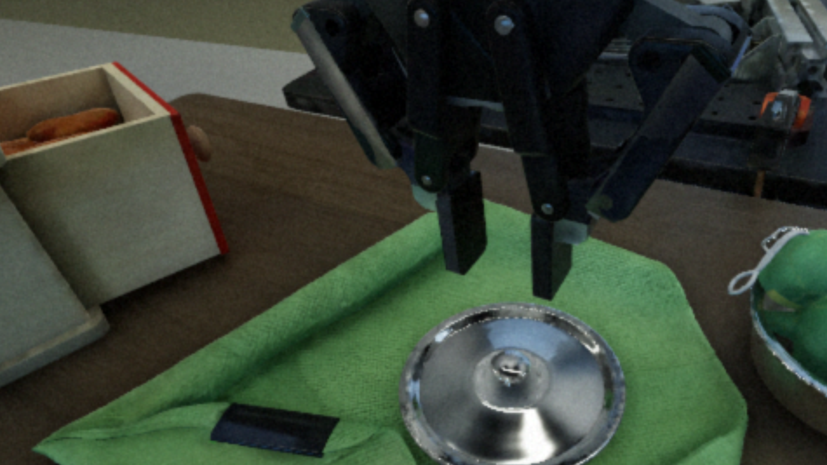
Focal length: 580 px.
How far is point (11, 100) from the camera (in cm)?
33.1
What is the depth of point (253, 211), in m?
0.386
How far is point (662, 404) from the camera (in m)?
0.243
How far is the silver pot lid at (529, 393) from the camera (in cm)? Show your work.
Physical size ≈ 9.7 cm
Opposite edges: (398, 393), (626, 393)
Apparent size = 626 − 398 = 228 px
Depth = focal length × physical size / apparent size = 580 × 9.7 / 228 = 24.7 cm
